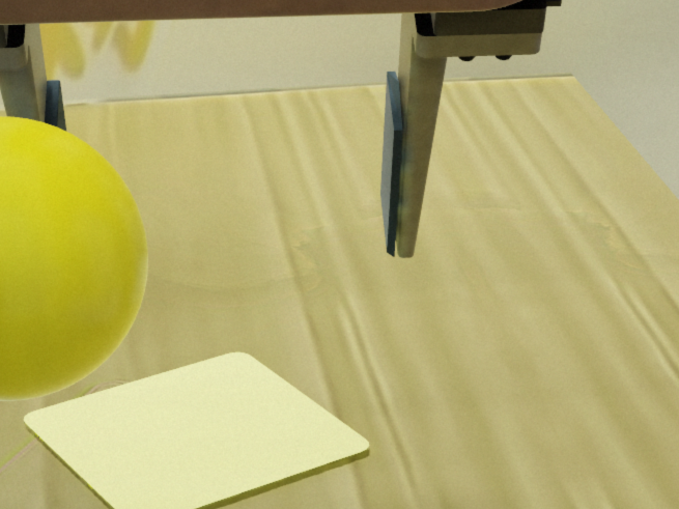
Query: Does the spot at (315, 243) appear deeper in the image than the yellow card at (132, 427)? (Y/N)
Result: Y
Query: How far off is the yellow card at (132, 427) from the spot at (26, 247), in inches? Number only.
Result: 13.8
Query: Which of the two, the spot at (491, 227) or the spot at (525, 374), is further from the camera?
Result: spot at (491, 227)
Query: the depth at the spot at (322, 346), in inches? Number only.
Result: 22.6
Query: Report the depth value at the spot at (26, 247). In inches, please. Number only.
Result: 6.9
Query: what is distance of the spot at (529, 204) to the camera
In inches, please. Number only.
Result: 26.9
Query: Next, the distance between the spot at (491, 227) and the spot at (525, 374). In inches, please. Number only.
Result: 4.6
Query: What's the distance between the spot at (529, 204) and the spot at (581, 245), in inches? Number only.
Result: 1.6
